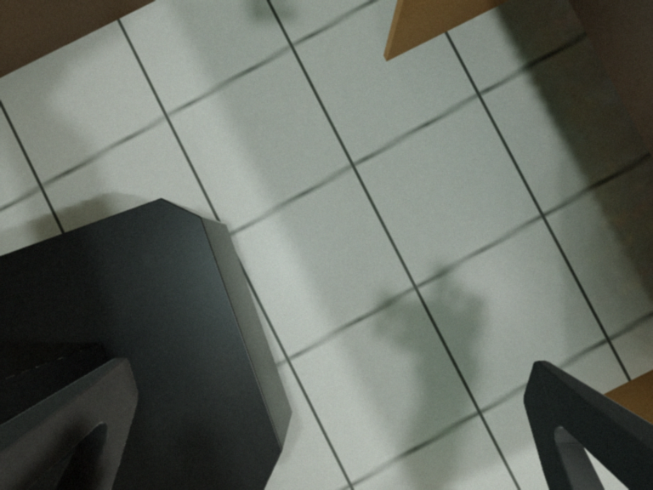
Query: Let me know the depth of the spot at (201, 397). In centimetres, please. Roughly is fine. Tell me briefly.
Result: Roughly 84 cm from the viewpoint.
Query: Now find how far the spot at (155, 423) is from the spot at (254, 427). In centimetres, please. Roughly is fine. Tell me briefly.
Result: 19 cm or so.
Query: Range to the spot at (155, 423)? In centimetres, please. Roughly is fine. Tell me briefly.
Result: I'd estimate 84 cm.
